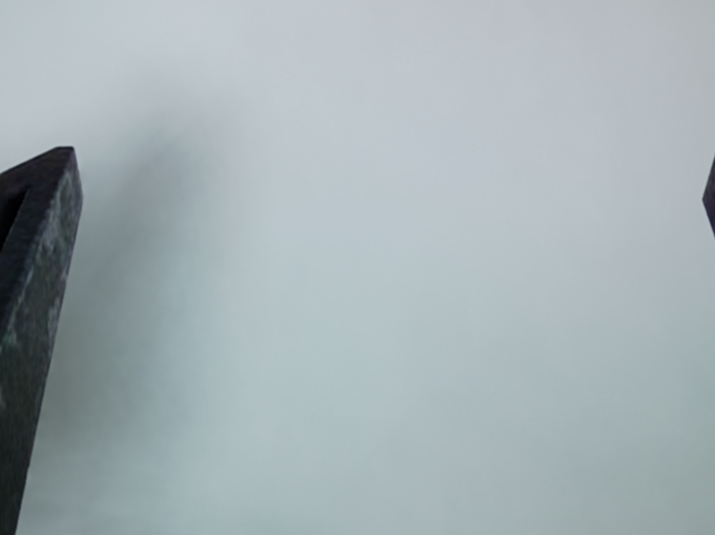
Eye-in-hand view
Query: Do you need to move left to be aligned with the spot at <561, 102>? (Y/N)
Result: N
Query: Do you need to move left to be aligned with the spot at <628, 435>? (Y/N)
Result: N
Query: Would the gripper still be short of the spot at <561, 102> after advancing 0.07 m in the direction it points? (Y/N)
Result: Y
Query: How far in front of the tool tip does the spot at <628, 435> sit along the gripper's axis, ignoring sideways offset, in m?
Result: Roughly 0.054 m ahead of the tips.
